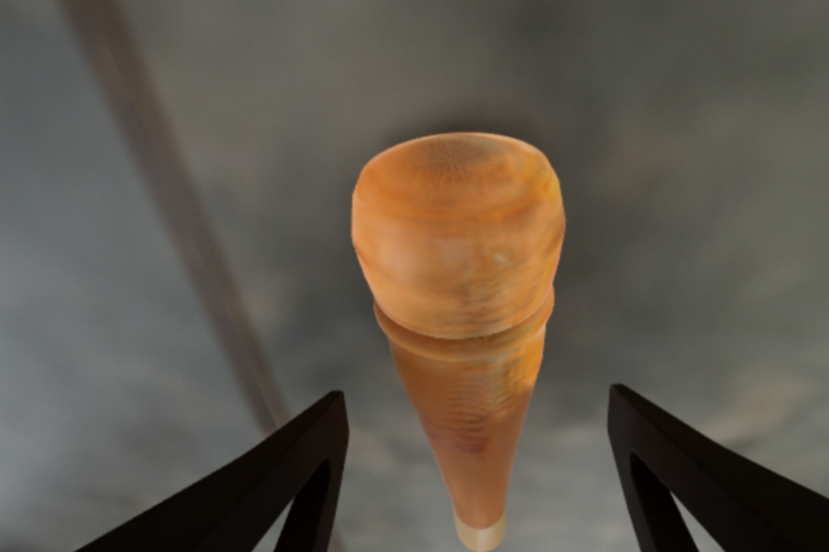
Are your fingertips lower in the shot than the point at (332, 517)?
No

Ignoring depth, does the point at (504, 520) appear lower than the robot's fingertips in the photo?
Yes

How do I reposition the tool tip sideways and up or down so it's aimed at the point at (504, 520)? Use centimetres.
Right: 0.9 centimetres and down: 4.9 centimetres

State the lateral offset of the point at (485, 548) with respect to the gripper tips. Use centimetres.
Right: 0.4 centimetres

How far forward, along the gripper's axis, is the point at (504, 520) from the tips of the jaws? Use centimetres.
0.8 centimetres

